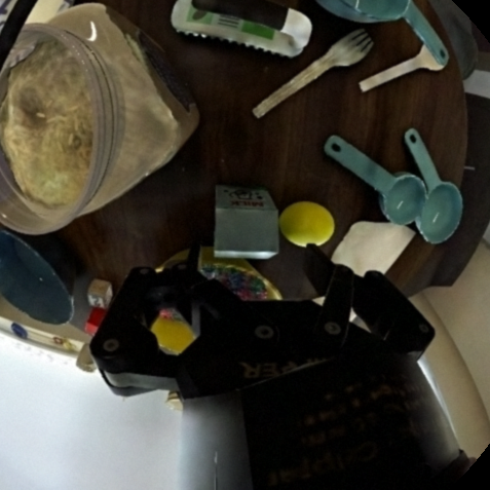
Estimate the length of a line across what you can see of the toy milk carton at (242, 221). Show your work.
Actual size ≈ 5.1 cm
Opposite edges: (214, 221), (278, 222)
Size in pixels = sqrt((278 - 214)^2 + (222 - 221)^2) = 64 px
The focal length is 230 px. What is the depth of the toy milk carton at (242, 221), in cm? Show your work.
Distance from the camera = focal length * actual size / size in pixels = 230 * 5.1 / 64 = 18.3 cm
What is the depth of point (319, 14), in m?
0.122
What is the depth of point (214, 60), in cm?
15.7
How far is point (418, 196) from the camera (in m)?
0.199
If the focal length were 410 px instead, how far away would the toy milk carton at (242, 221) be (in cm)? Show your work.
Distance from the camera = focal length * actual size / size in pixels = 410 * 5.1 / 64 = 32.7 cm
